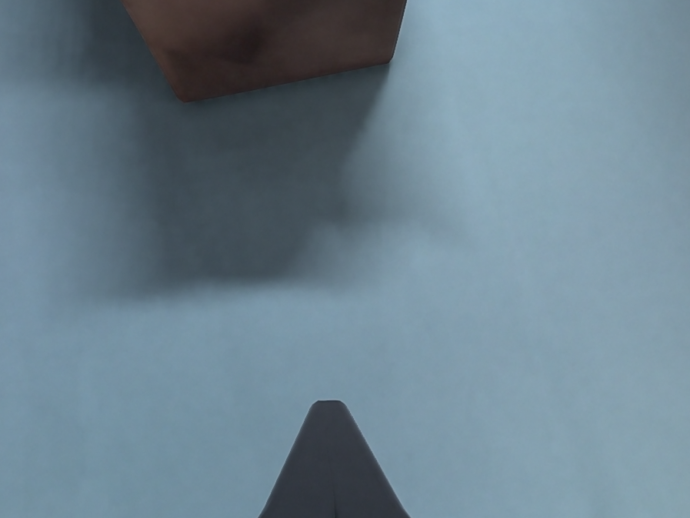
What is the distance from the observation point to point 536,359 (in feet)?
1.19

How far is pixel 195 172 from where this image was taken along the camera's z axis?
14.64 inches

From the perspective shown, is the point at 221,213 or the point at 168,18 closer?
the point at 168,18

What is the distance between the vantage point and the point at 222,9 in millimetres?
288

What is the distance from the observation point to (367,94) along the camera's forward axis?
0.38m

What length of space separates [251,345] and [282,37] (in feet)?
0.48

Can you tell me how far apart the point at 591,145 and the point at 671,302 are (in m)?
0.09

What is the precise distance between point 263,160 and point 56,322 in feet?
0.43

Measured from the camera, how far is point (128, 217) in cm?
36.9

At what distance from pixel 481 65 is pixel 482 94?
16 mm

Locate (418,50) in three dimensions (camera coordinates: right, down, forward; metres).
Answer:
(0.038, -0.109, 0.381)

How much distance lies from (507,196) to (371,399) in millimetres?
123

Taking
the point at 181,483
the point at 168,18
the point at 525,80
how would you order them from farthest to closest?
the point at 525,80
the point at 181,483
the point at 168,18

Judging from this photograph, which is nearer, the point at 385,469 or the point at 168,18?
the point at 168,18

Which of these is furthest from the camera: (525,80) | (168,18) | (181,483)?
(525,80)

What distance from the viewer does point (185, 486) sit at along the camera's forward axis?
13.91 inches

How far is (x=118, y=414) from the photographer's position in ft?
1.17

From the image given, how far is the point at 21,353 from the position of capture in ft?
1.18

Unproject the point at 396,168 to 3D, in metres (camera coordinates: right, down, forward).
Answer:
(0.026, -0.046, 0.373)

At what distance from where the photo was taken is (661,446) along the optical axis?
35.7 cm

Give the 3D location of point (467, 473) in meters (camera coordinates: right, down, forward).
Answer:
(0.059, 0.104, 0.355)

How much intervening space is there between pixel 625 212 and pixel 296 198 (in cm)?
16.7
